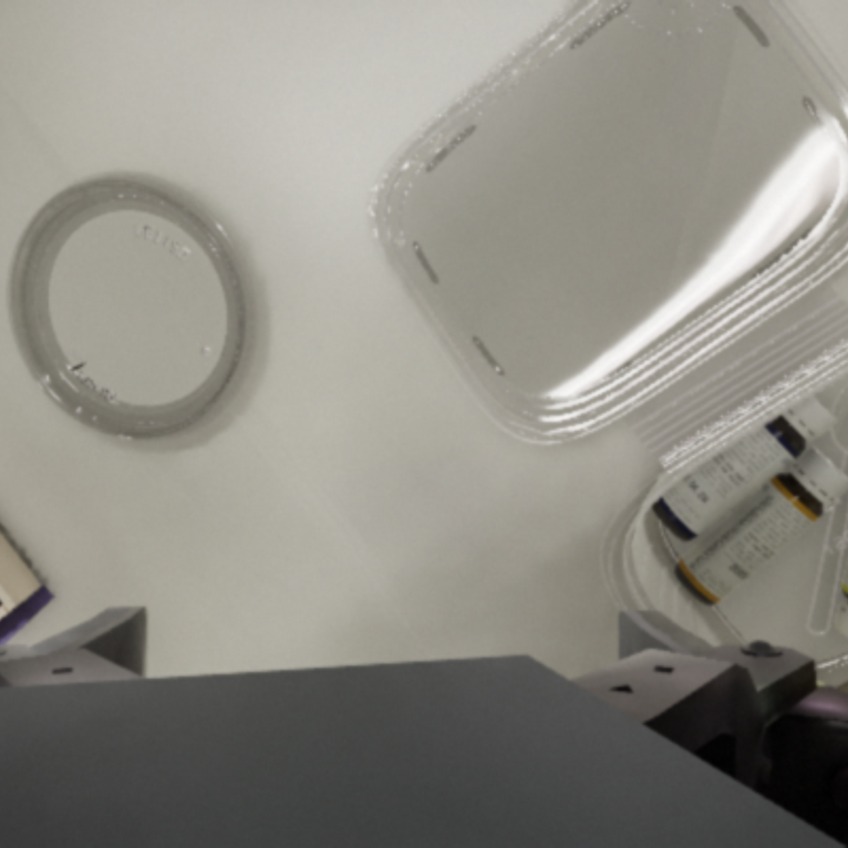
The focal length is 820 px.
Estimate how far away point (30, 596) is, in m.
0.449
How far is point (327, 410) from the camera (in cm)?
38.9
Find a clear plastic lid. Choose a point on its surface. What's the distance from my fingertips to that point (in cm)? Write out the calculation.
Where the fingertips would meet: pixel (391, 650), depth ≈ 16.2 cm
Clear plastic lid: pixel (160, 359), depth ≈ 39.7 cm
Ahead = object depth - fingertip depth = 39.7 - 16.2 = 23.5 cm
Right of the fingertips ≈ -11.8 cm
Down from the fingertips ≈ -7.6 cm
Total distance = sqrt(ahead^2 + right^2 + down^2) = sqrt(23.5^2 + (-11.8)^2 + (-7.6)^2) = 27.4 cm
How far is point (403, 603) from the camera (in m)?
0.406
